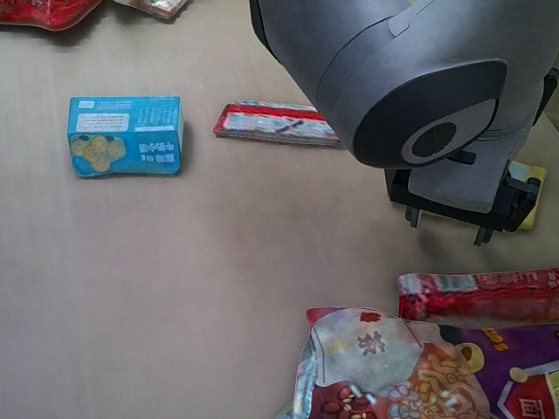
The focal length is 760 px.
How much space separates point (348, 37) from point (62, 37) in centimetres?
60.0

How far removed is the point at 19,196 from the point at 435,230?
0.437 meters

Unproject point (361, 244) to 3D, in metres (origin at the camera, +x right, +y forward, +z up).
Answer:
(0.082, 0.767, -0.035)

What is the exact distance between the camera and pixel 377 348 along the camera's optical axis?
2.108 ft

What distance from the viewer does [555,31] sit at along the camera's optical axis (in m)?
0.489

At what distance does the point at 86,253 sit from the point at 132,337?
0.112m

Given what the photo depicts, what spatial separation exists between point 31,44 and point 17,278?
0.366 m

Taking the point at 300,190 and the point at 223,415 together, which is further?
the point at 300,190

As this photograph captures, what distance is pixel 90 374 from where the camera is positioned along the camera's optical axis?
67.7 cm

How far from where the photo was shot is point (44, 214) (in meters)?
0.794

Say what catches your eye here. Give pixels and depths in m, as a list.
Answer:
- blue box [139, 120]: 0.828 m

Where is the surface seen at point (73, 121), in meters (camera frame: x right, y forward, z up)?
(-0.223, 0.826, 0.095)

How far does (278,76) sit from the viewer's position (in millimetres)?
931

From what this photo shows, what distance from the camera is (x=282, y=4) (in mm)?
517

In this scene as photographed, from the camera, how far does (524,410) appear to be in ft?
1.995

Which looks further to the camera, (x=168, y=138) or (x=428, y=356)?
(x=168, y=138)

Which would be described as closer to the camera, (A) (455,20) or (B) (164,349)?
(A) (455,20)

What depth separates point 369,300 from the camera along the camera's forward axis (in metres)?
0.725
